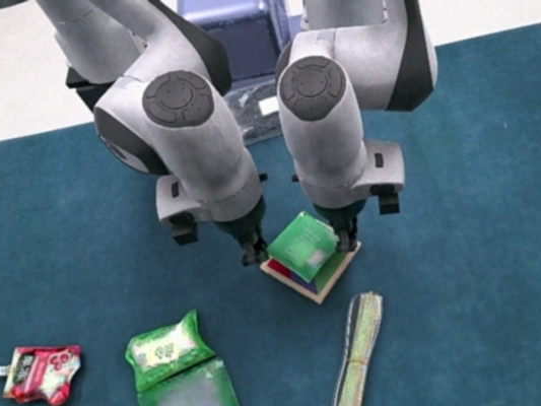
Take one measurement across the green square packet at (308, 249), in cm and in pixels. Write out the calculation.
True size: about 8.1 cm
Edge pixels: (285, 230), (323, 261)
Size in pixels = sqrt((323 - 285)^2 + (261 - 230)^2) = 49 px
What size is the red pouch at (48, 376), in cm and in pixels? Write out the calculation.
True size: about 10.4 cm
Edge pixels: (6, 376), (72, 376)
Size in pixels = 72 - 6 = 66 px
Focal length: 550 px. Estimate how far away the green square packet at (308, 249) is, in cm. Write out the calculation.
Distance from the camera = focal length * true size / size in pixels = 550 * 8.1 / 49 = 90.9 cm
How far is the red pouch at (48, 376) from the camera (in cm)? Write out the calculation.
Distance from the camera = focal length * true size / size in pixels = 550 * 10.4 / 66 = 86.7 cm
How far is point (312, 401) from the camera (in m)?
0.78
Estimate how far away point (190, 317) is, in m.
0.84
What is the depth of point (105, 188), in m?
1.00
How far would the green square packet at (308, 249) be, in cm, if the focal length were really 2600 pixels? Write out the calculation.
Distance from the camera = focal length * true size / size in pixels = 2600 * 8.1 / 49 = 429.8 cm
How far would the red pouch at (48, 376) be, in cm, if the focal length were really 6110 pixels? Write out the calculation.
Distance from the camera = focal length * true size / size in pixels = 6110 * 10.4 / 66 = 962.8 cm
